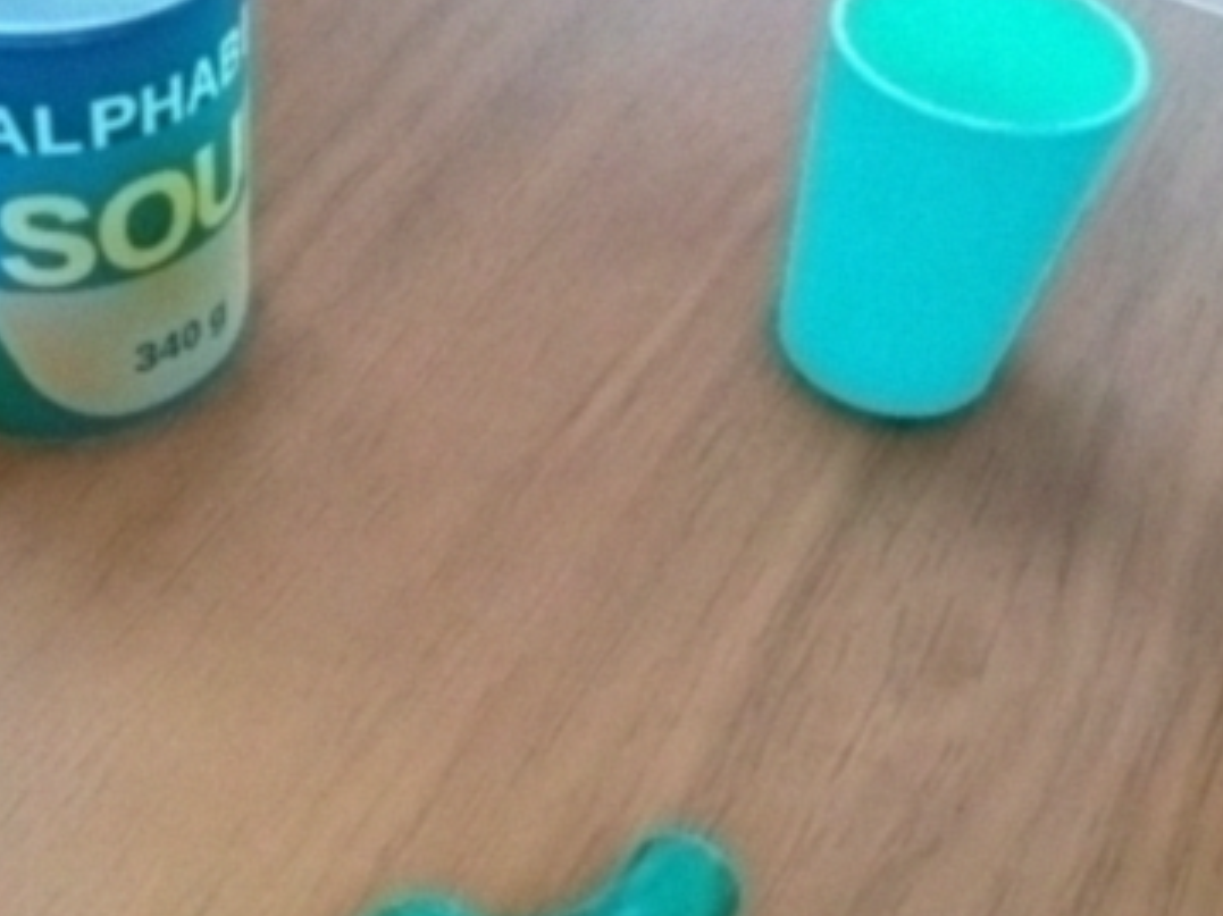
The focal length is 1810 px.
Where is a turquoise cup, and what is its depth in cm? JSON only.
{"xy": [918, 185], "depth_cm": 27.6}
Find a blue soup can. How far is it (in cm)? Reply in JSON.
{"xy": [18, 301], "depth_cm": 27.8}
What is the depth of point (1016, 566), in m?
0.289
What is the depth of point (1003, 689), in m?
0.271
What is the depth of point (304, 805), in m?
0.251
